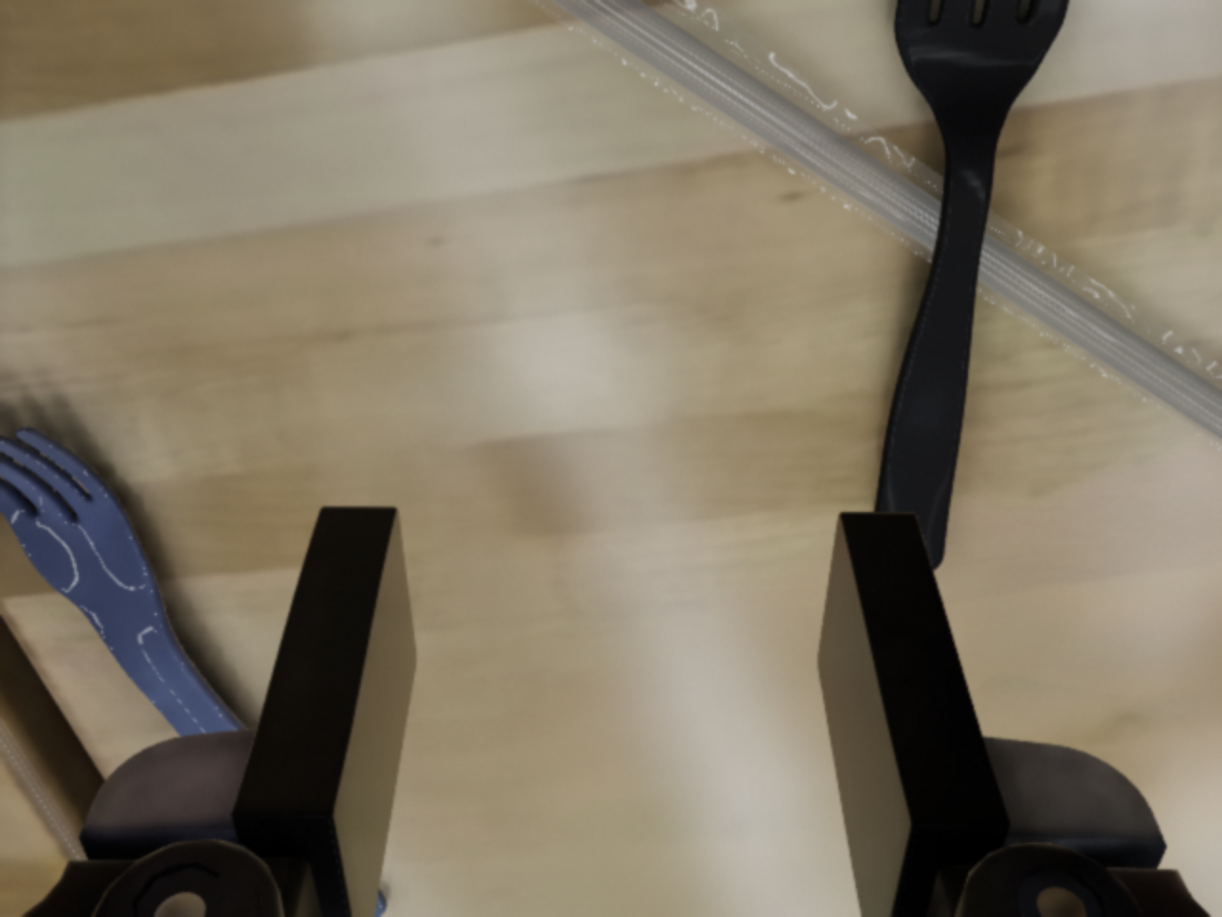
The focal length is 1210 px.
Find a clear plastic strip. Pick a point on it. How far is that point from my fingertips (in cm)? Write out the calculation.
Where the fingertips would meet: pixel (617, 575), depth ~ 12.3 cm
Clear plastic strip: pixel (877, 170), depth ~ 20.4 cm
Ahead = object depth - fingertip depth = 20.4 - 12.3 = 8.1 cm
Right of the fingertips ~ 4.4 cm
Down from the fingertips ~ -6.0 cm
Total distance = sqrt(ahead**2 + right**2 + down**2) = sqrt(8.1**2 + 4.4**2 + (-6.0)**2) = 11.0 cm
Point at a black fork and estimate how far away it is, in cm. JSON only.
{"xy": [927, 388], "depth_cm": 23.0}
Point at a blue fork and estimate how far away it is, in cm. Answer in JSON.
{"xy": [81, 562], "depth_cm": 26.5}
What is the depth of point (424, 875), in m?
0.33
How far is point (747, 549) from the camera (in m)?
0.26
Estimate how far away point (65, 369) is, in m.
0.24
